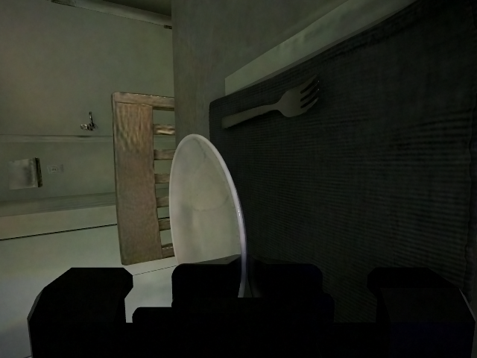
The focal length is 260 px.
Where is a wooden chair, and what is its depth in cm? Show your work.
Position in the image: (136, 230)
Edges: (142, 94), (147, 261)
Apparent span = sqrt((147 - 142)^2 + (261 - 94)^2) = 167 px
Physical span: about 41.6 cm
Depth = focal length * physical span / apparent span = 260 * 41.6 / 167 = 64.8 cm
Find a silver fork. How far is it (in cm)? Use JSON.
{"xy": [293, 101], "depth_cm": 23.4}
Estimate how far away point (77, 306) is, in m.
0.10
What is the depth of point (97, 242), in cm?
166.0
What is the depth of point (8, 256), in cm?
145.1
